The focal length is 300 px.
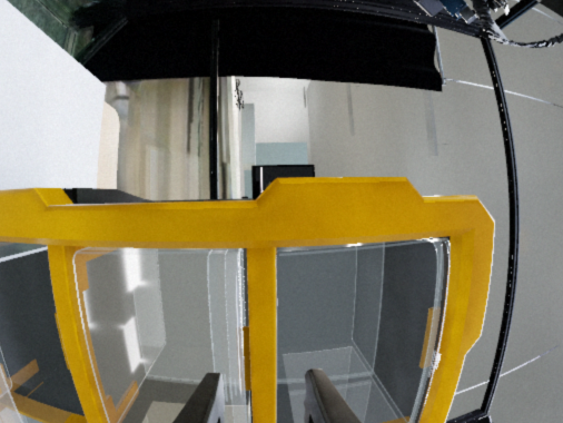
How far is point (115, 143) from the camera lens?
423mm

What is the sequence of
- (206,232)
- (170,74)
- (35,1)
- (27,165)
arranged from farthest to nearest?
(170,74) → (35,1) → (27,165) → (206,232)

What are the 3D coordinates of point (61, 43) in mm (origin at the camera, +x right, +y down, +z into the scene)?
(-875, -675, 831)

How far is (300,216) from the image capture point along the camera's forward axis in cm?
10.5

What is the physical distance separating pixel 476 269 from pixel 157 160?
1506 mm

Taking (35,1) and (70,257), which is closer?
(70,257)

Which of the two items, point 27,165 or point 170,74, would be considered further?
point 170,74

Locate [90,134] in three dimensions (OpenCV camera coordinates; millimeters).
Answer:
(-237, -96, 310)

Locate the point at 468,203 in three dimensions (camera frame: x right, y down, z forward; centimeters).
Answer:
(8.1, -0.3, 11.2)

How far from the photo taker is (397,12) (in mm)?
1010

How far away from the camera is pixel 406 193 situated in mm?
109

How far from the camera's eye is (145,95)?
1391mm

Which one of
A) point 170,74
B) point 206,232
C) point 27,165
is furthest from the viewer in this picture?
point 170,74

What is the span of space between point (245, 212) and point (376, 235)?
0.050 meters

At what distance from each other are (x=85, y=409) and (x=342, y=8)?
4.436 feet

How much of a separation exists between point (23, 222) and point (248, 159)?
160.2 centimetres

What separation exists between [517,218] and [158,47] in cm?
177.4

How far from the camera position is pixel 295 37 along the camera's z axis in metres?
1.147

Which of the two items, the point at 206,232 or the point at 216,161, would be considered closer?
the point at 206,232

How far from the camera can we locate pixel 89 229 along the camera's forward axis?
99 mm

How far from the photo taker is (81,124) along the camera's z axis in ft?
0.940

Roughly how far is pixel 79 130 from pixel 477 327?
400mm

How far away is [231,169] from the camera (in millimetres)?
1433
